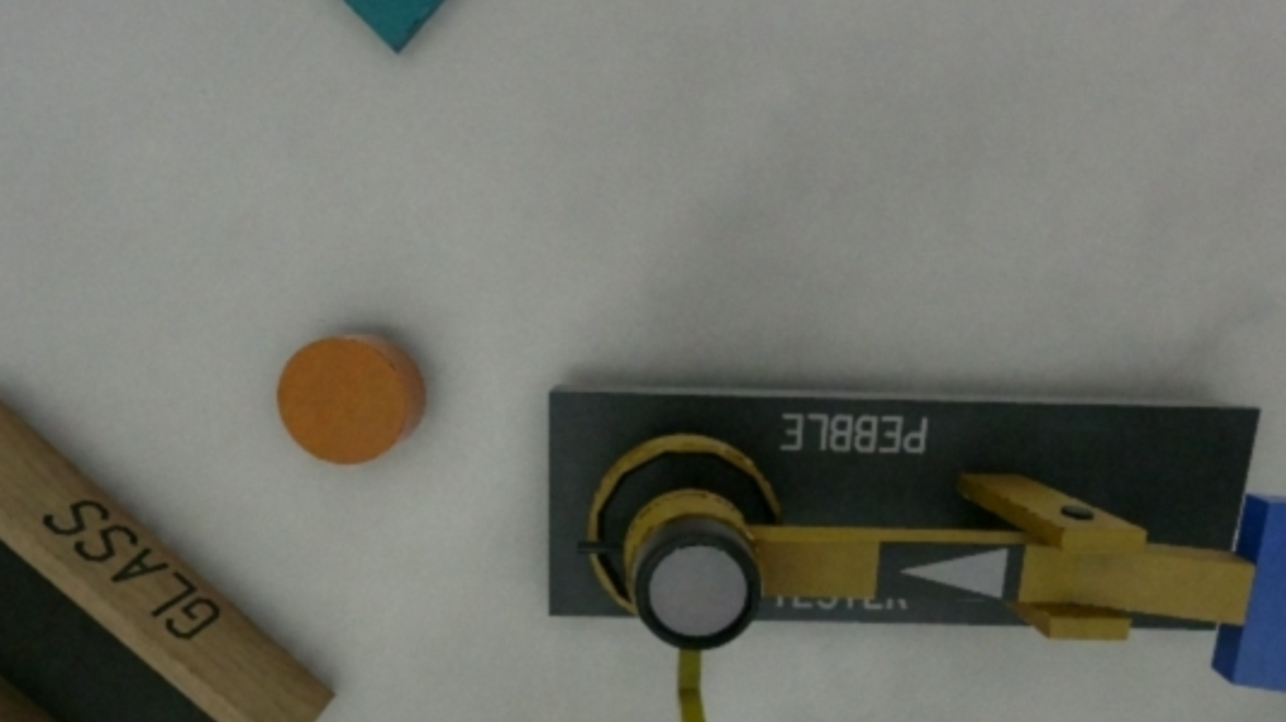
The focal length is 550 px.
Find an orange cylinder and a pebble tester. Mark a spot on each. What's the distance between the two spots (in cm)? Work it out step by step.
Orange cylinder: at (350, 403), depth ≈ 15.1 cm
Pebble tester: at (942, 484), depth ≈ 15.6 cm
Gap in the image plane ≈ 16.9 cm
Depth gap = 15.6 - 15.1 = 0.5 cm
Total distance = √(gap in the image plane² + depth gap²) = √(16.9² + 0.5²) = 16.9 cm
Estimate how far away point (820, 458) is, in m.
0.155
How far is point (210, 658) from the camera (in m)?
0.159
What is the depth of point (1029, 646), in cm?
18.0
